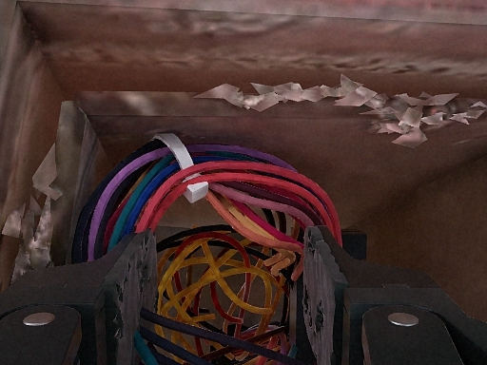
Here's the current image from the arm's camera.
Pixel (398, 149): lateral and vertical shift needed to align the TCP?
A: right 4.1 cm, down 2.4 cm
B: left 4.1 cm, up 2.4 cm
C: right 4.1 cm, up 2.4 cm
D: left 4.1 cm, down 2.4 cm
Answer: C
Give the lateral move that would center the gripper on pixel (360, 171).
A: right 3.6 cm
B: left 3.6 cm
Answer: A
How far do the fingertips need to slide left or right to match up with pixel (432, 169)?
A: left 5.5 cm
B: right 5.5 cm
Answer: B
how far ahead of the gripper tips is pixel (398, 149) along its axis
Use centimetres.
Answer: 1.8 cm.
Forward distance along the gripper's axis, fingertips to pixel (432, 169)?
A: 3.7 cm
B: 7.5 cm
C: 1.8 cm
D: 0.9 cm
Answer: A
find the forward offset of pixel (360, 171) from the fingertips along the approach axis
A: 1.8 cm
B: 8.0 cm
C: 17.0 cm
D: 3.8 cm
Answer: D
